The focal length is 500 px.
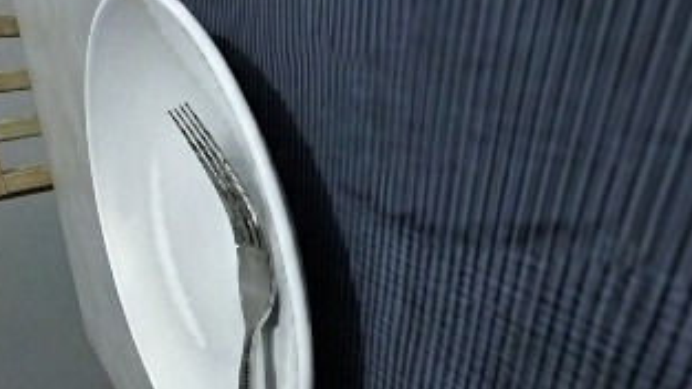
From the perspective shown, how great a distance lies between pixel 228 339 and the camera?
186 mm

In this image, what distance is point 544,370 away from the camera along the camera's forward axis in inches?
3.86

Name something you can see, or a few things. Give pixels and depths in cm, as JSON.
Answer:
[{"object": "fork", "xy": [253, 277], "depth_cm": 15.5}]

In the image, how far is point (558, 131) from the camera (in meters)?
0.09

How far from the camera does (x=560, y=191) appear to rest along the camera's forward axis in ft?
0.30

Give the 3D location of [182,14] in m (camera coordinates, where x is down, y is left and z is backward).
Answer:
(-0.046, 0.044, -0.130)

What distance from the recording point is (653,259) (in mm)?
82

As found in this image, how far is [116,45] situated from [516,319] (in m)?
0.18

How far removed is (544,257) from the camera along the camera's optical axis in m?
0.10

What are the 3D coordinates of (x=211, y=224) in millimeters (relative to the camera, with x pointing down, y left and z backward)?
(12, 51, -177)

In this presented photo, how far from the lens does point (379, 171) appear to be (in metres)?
0.12

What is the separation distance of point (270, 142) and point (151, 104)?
0.08 meters

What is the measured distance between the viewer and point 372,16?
11.6 centimetres

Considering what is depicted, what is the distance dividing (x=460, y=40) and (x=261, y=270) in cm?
8.5
